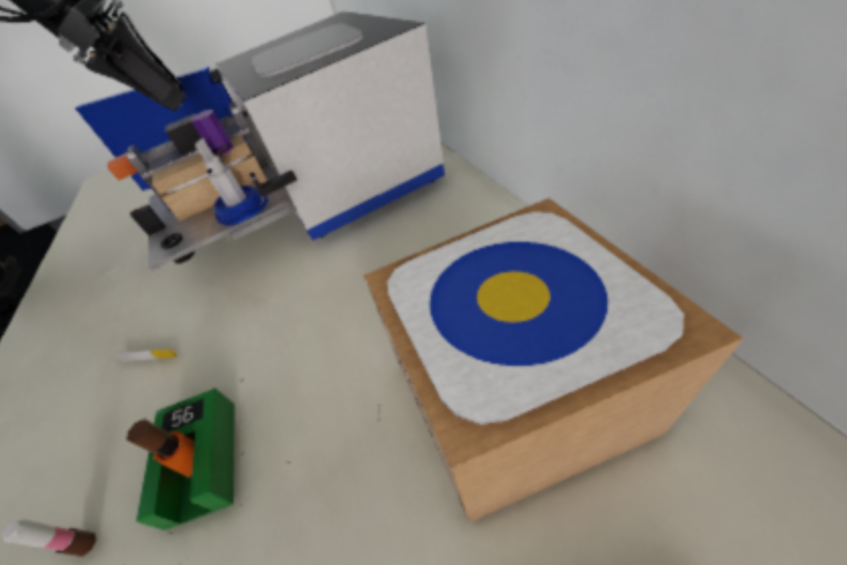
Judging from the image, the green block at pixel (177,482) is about 0.095 meters long.
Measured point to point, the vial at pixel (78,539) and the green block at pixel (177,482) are 0.077 meters apart.
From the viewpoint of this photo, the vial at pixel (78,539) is 0.269 meters away.
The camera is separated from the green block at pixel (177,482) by 0.283 meters.
